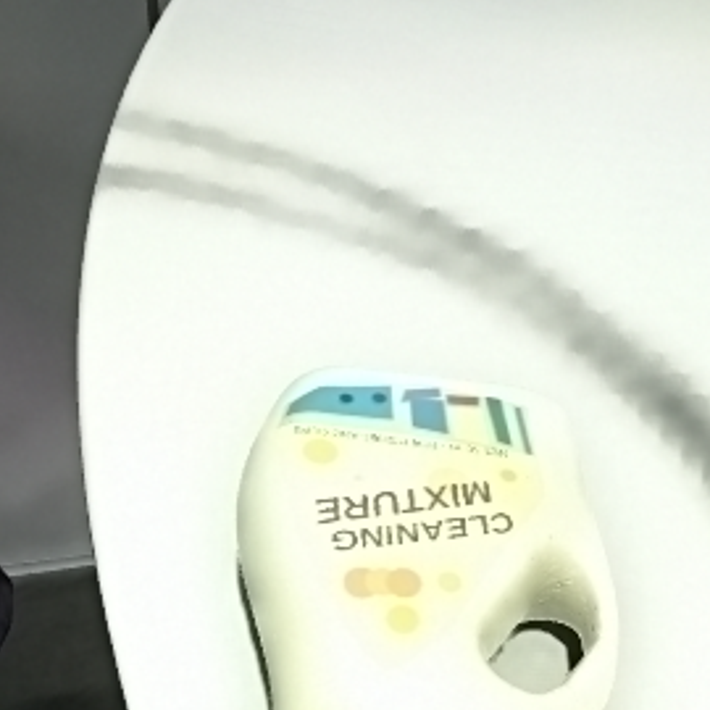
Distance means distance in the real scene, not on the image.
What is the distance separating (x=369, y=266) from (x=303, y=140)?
0.055 meters

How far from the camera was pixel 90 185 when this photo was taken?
1085 millimetres

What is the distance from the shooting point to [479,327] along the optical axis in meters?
0.258

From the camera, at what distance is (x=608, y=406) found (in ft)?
0.792

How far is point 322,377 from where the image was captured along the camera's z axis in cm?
20.1

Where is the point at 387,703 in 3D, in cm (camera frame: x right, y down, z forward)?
(0.5, 5.0, 15.5)

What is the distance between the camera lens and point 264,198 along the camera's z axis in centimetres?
28.9

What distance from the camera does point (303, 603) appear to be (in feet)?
0.550

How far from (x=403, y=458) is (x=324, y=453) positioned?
1.3cm

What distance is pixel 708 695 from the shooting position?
0.190 m

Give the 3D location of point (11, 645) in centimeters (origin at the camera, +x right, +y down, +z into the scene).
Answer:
(-43.1, 36.8, 138.5)

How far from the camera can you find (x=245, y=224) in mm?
281

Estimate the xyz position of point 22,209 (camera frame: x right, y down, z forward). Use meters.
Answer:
(-0.314, -0.135, 1.087)

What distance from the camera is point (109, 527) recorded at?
0.694ft
